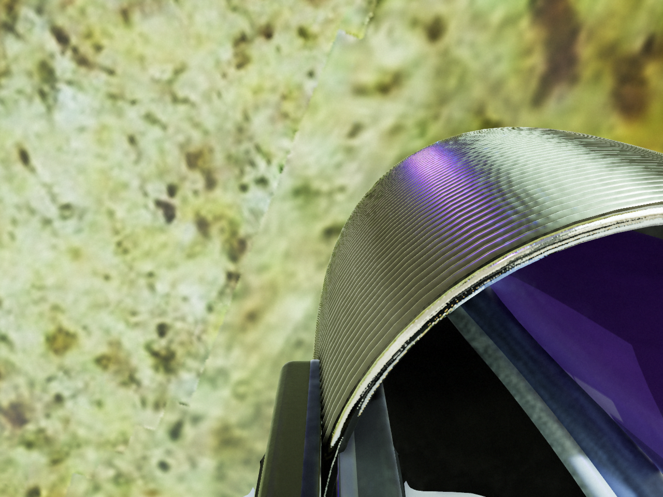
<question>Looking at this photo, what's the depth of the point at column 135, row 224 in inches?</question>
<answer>~7.2 inches</answer>
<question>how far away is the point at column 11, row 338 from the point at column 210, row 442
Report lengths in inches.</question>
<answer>~3.0 inches</answer>
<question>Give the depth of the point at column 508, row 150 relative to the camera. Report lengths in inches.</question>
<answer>~3.4 inches</answer>
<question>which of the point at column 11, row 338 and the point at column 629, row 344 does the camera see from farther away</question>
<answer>The point at column 11, row 338</answer>
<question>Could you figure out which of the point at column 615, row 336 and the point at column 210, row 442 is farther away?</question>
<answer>The point at column 210, row 442</answer>
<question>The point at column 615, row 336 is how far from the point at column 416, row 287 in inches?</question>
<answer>~1.7 inches</answer>
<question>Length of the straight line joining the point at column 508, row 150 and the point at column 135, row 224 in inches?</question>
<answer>~5.2 inches</answer>
